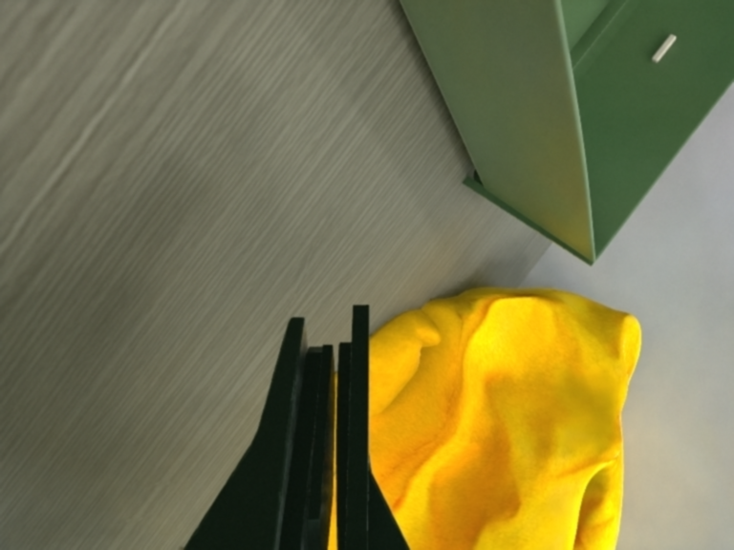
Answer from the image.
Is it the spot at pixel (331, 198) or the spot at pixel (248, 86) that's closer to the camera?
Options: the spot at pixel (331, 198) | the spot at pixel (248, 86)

the spot at pixel (248, 86)

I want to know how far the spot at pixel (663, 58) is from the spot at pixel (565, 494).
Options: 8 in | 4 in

8 in

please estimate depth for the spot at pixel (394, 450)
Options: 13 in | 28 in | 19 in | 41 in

13 in

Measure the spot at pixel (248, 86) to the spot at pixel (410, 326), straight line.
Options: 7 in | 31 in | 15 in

7 in

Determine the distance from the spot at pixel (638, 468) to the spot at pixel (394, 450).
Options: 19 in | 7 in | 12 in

7 in

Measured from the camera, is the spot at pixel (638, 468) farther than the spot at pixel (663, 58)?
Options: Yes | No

Yes

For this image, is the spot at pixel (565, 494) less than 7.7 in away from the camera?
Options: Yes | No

No

